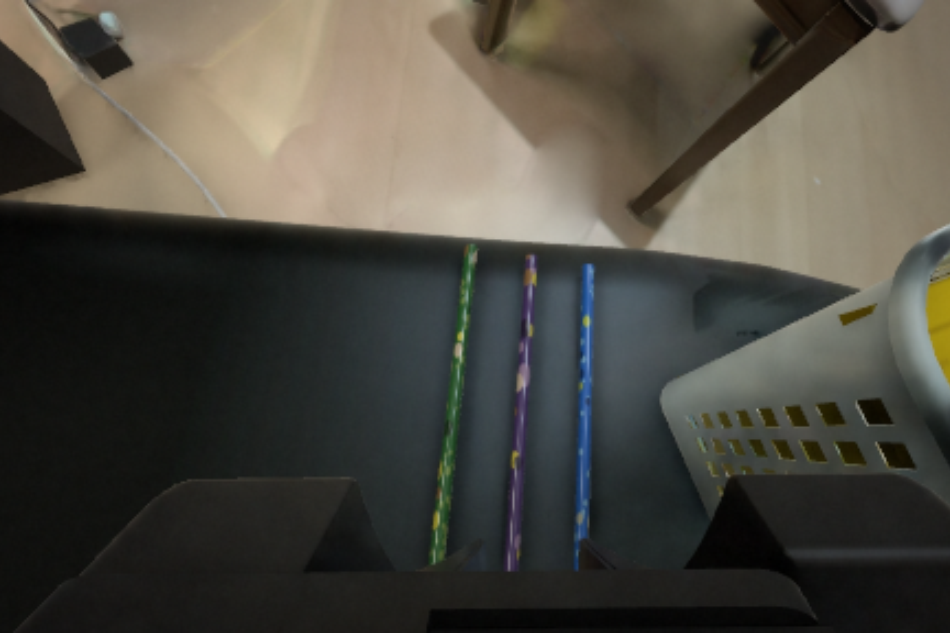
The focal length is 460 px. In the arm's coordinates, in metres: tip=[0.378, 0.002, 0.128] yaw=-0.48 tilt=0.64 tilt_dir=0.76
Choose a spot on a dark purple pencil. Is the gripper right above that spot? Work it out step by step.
Dark purple pencil: pixel (526, 337)
Spot straight below the gripper: (487, 497)
Offset right in the image ≈ 0.021 m
Offset up in the image ≈ 0.082 m
Image right, in the arm's axes = (cos(yaw), sin(yaw)) = (cos(-0.48), sin(-0.48)) = (0.887, -0.462)
Image up, in the arm's axes = (-sin(yaw), cos(yaw)) = (0.462, 0.887)
Move = offset right × image right + offset up × image up = 0.021 × (0.887, -0.462) + 0.082 × (0.462, 0.887) = (0.057, 0.063) m
Goal = tip + move = (0.378, 0.002) + (0.057, 0.063) = (0.435, 0.065) m
Length of the move = √(0.057² + 0.063²) = 0.085 m
Lined up (within 0.02 m)? 0.085 ≥ 0.02, so no
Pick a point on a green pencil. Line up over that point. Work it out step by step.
Green pencil: pixel (467, 275)
Spot straight below the gripper: (487, 497)
Offset right in the image ≈ -0.011 m
Offset up in the image ≈ 0.115 m
Image right, in the arm's axes = (cos(yaw), sin(yaw)) = (cos(-0.48), sin(-0.48)) = (0.887, -0.462)
Image up, in the arm's axes = (-sin(yaw), cos(yaw)) = (0.462, 0.887)
Move = offset right × image right + offset up × image up = -0.011 × (0.887, -0.462) + 0.115 × (0.462, 0.887) = (0.043, 0.107) m
Goal = tip + move = (0.378, 0.002) + (0.043, 0.107) = (0.421, 0.109) m
Length of the move = √(0.043² + 0.107²) = 0.115 m
Lined up already (within 0.02 m)? 0.115 ≥ 0.02, so no
